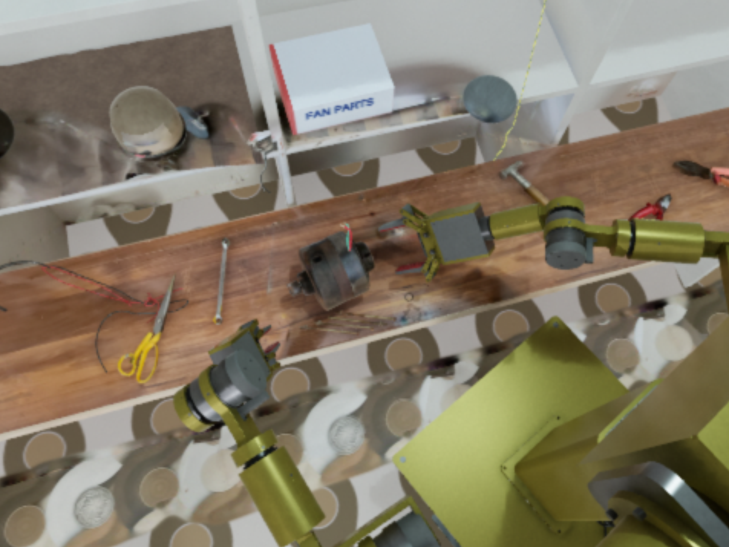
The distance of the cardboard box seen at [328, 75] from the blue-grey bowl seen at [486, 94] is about 292 millimetres.
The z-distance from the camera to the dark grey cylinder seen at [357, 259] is 1198 millimetres.
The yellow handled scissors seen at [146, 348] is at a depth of 1254 millimetres.
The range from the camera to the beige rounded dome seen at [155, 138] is 1116 millimetres.
